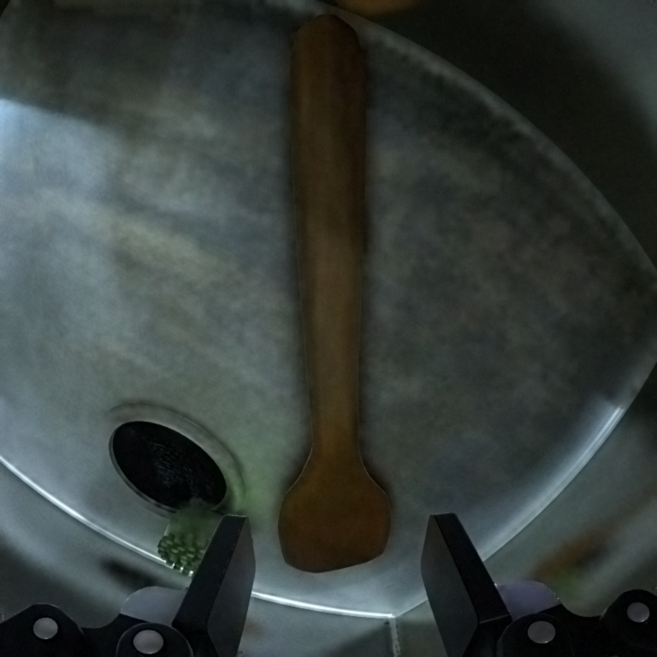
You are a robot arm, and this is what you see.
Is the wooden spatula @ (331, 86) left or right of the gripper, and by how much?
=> left 0.2 centimetres
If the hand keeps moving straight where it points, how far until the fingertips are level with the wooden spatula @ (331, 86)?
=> 3.6 centimetres
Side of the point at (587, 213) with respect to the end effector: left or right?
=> right
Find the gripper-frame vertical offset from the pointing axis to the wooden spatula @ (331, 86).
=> up 14.7 centimetres
